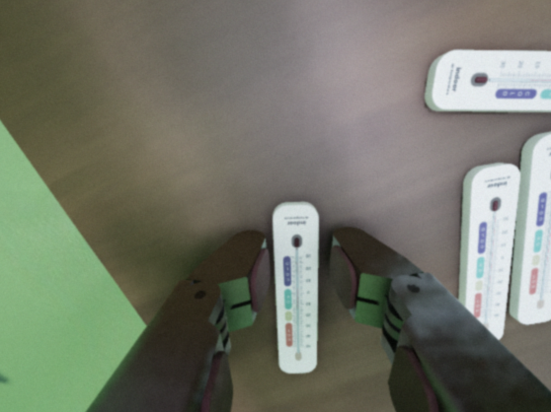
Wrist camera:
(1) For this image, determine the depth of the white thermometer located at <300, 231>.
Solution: 162 mm.
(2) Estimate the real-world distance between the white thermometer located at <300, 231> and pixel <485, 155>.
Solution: 130 mm.
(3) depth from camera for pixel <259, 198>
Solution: 166 mm.
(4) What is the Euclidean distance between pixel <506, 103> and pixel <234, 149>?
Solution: 163 mm.
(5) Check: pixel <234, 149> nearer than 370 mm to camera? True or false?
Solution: True.
